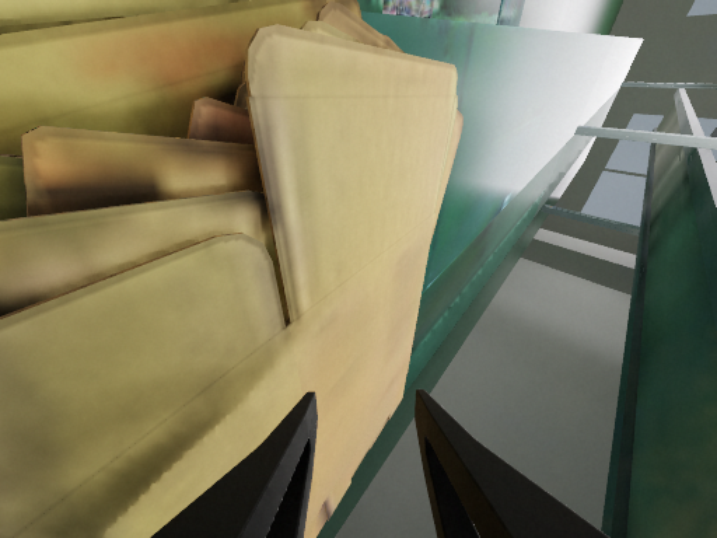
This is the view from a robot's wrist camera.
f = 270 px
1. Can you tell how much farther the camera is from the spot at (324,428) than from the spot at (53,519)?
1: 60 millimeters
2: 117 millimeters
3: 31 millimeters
2: 117 millimeters
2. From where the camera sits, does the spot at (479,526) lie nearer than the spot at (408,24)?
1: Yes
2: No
1: Yes
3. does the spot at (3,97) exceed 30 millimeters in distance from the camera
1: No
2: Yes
2: Yes
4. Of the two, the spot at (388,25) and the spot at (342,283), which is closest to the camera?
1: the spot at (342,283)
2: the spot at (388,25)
1: the spot at (342,283)
